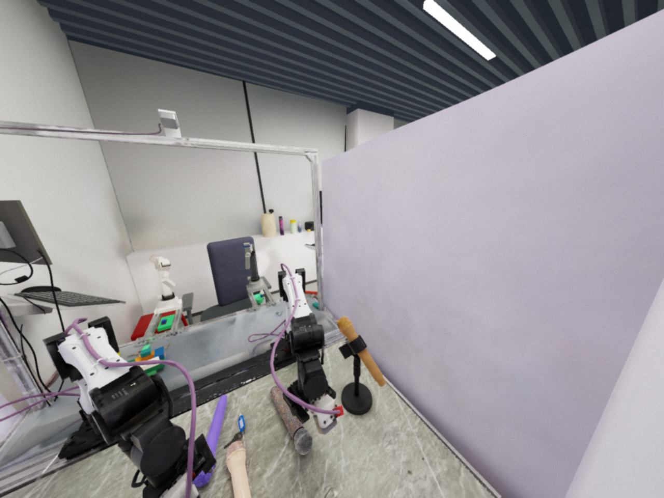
What's the depth of the golden-brown microphone @ [364, 357] in this frame?
63.4 cm or so.

Judging from the image, how far is point [264, 375] from the peach microphone @ [241, 491]?
Somewhere around 35.6 cm.

what is distance of the peach microphone @ [241, 491] to the camera
47.6 cm from the camera.

Less than 35 cm from the camera: is that where the black round-based stand @ [355, 399] is? Reply YES or NO.
NO

Distance of point [430, 147] from the lens?
Depth: 56.9 cm.

Going by depth from the camera, is the purple microphone @ [215, 429] the nearer one relative to point [216, 264]? Reply YES or NO.
YES

I'd like the distance from the camera to point [356, 406].
About 67.5 cm from the camera.

